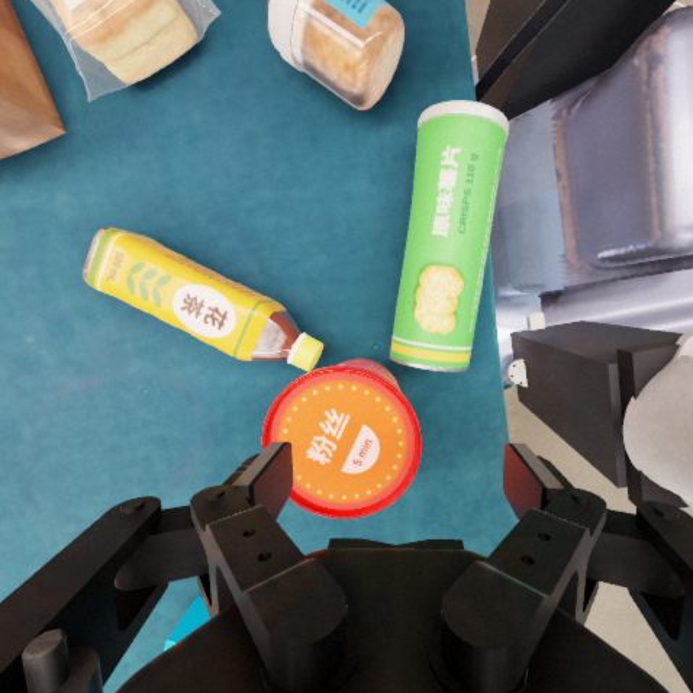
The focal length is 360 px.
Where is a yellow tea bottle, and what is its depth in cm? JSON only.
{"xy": [141, 283], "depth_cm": 30.5}
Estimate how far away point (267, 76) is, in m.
0.33
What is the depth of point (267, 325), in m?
0.31
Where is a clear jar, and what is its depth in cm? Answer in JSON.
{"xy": [367, 31], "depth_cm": 25.8}
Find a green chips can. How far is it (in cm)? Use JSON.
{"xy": [450, 155], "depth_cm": 27.0}
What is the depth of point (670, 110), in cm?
30.7
